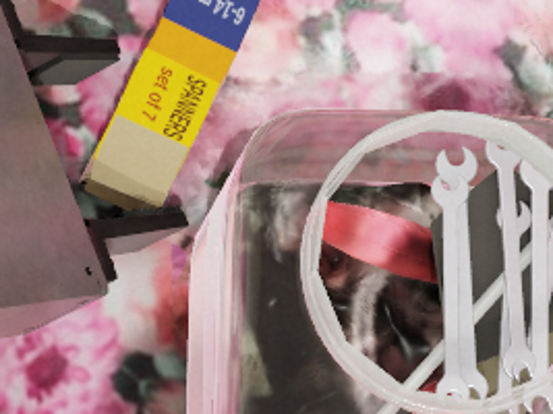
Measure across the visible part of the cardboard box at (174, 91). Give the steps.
Actual size ~ 3.7 cm
Edge pixels: (132, 70), (209, 109)
Size in the image = sqrt((209 - 132)**2 + (109 - 70)**2) = 86 px
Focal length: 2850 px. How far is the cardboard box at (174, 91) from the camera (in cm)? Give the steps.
Depth = focal length * actual size / size in the image = 2850 * 3.7 / 86 = 122.6 cm
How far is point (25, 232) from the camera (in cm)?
109.6
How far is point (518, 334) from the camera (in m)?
1.06
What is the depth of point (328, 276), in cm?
115.2
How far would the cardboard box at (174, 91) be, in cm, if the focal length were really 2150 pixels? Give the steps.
Depth = focal length * actual size / size in the image = 2150 * 3.7 / 86 = 92.5 cm
